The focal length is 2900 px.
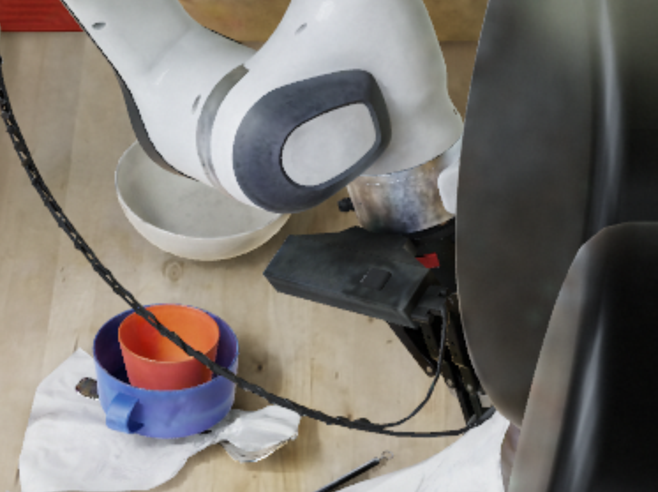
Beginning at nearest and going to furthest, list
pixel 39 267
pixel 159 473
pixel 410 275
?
pixel 410 275
pixel 159 473
pixel 39 267

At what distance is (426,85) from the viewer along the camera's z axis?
189.5 centimetres

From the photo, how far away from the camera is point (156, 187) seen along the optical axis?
2.286 metres

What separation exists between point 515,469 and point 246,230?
1.271 m

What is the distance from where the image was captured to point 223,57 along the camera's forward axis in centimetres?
190.6

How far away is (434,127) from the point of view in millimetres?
1911

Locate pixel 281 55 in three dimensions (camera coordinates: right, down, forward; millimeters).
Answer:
(-31, -122, 1861)

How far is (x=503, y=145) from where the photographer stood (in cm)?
119.3

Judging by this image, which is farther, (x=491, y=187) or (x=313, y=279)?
(x=313, y=279)

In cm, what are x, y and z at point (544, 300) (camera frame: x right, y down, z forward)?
(8.3, 2.1, 111.8)

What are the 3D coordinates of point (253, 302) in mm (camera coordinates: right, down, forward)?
(-58, 43, 2215)

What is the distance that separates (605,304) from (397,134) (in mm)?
1005

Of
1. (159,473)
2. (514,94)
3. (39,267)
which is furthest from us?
(39,267)

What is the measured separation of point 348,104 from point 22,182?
20.94 inches

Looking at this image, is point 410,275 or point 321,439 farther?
point 321,439

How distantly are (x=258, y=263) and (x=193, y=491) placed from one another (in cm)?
24.6

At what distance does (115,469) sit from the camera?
207.3 cm

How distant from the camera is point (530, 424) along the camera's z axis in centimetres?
98.8

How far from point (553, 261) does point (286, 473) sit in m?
0.991

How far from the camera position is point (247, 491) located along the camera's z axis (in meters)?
2.068

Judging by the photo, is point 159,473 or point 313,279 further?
point 159,473

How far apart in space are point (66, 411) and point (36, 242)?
198mm

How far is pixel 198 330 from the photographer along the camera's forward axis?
213.9 centimetres
